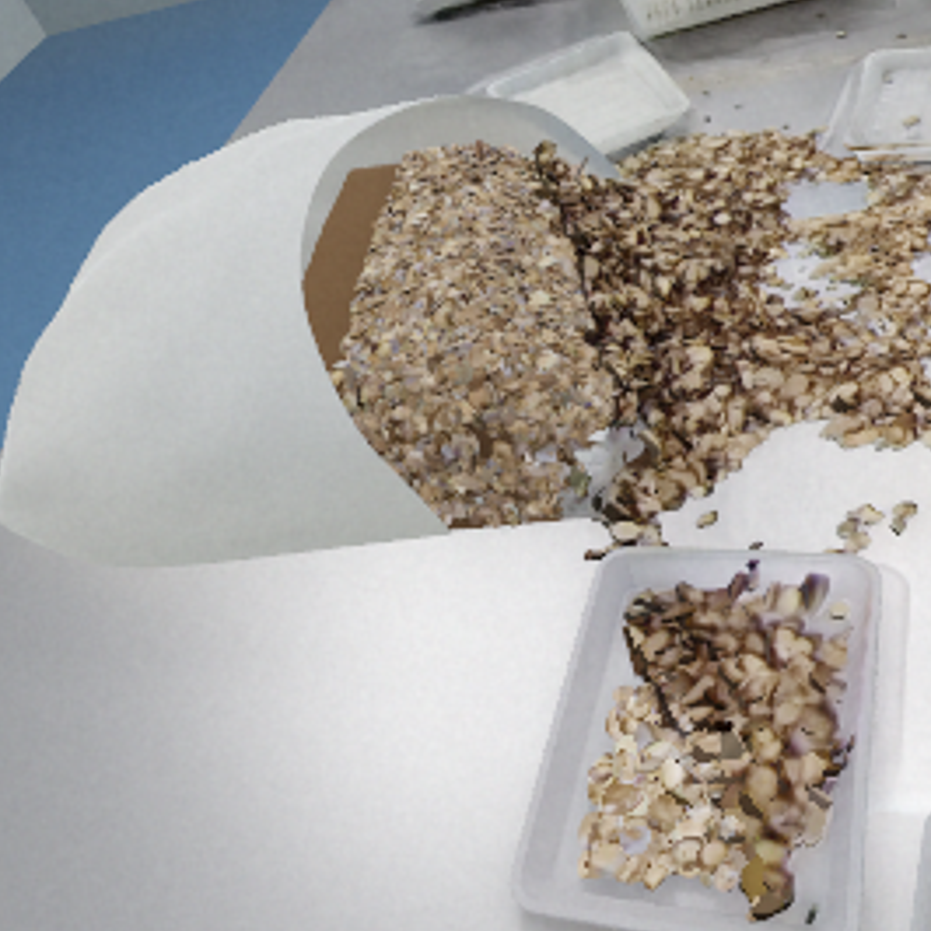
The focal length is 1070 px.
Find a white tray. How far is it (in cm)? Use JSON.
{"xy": [677, 915], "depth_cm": 62.4}
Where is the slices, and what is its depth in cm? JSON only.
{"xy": [687, 789], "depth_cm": 67.4}
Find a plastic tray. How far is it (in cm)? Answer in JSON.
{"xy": [887, 134], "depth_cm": 114.5}
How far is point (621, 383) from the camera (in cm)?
88.4
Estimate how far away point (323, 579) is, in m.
0.912
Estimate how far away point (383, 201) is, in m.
1.084
